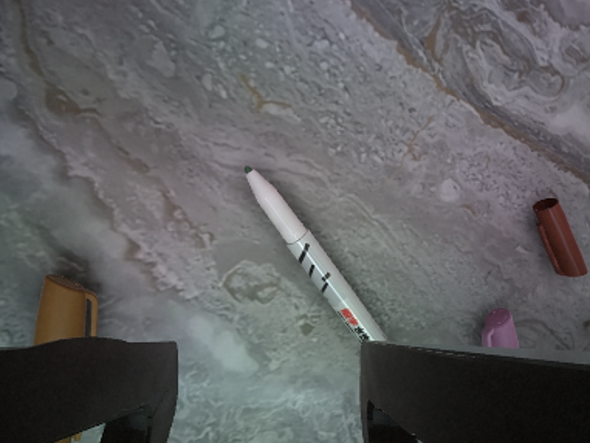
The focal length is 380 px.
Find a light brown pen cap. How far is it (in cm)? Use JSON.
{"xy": [70, 307], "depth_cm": 11.4}
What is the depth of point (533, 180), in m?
0.181
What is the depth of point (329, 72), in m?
0.144
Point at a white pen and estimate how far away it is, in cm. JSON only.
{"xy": [327, 285], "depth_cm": 14.2}
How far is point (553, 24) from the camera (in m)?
0.174
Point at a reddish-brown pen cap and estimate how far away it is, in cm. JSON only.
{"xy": [553, 220], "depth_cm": 17.3}
